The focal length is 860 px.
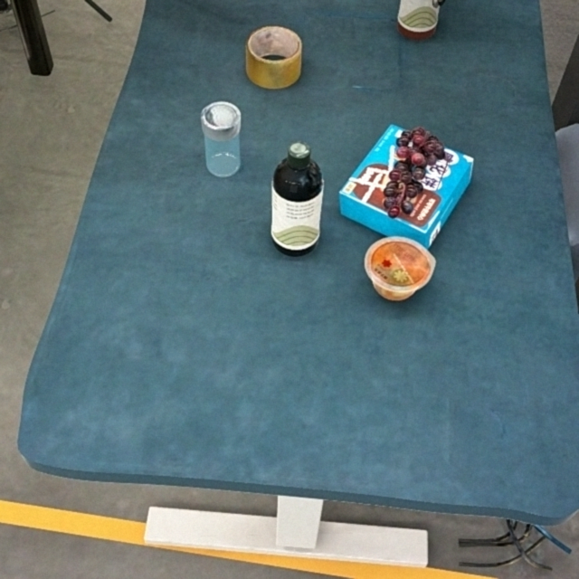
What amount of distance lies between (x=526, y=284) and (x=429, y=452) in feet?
0.98

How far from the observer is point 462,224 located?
1.25 metres

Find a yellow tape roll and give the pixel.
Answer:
[263,67]

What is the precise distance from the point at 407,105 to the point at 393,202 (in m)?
0.28

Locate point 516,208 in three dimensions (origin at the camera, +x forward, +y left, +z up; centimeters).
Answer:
(127.6, -33.7, 12.0)

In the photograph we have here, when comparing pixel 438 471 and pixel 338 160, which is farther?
pixel 338 160

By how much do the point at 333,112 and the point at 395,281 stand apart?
0.38 meters

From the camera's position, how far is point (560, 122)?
1761 mm

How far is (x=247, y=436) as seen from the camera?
1055 millimetres

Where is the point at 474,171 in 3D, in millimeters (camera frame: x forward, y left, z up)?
(1316, -284, 181)

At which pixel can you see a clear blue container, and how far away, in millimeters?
[218, 153], 1250 millimeters

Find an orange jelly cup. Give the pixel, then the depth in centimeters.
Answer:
(412,262), 114.4 centimeters

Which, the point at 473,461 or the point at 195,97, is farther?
the point at 195,97

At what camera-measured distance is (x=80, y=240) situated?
1.22 meters

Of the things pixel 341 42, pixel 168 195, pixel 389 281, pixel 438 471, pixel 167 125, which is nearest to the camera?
pixel 438 471

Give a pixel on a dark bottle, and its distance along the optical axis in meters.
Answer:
[298, 203], 1.112 meters

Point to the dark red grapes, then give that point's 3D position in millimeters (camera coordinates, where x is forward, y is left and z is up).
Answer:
(419, 151), at (1227, -186, 197)

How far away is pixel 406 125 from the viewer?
4.488ft

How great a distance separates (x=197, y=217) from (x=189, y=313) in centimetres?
16.6

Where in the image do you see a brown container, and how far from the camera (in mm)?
(423, 23), 1451 mm

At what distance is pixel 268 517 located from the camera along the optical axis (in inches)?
69.36

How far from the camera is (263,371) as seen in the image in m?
1.11

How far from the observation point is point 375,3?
1540 millimetres
